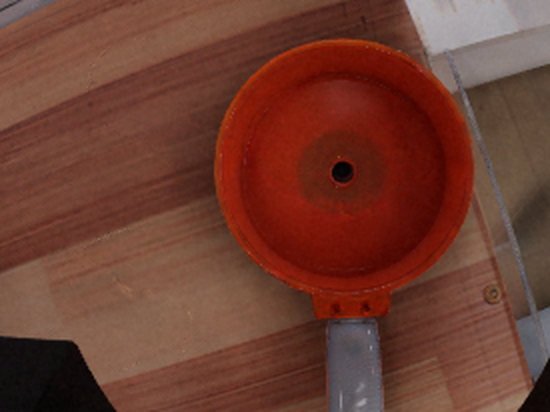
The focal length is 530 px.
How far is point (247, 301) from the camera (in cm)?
20.6
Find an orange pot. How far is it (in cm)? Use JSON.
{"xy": [345, 157], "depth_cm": 20.6}
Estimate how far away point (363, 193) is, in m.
0.206
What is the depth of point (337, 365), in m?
0.179
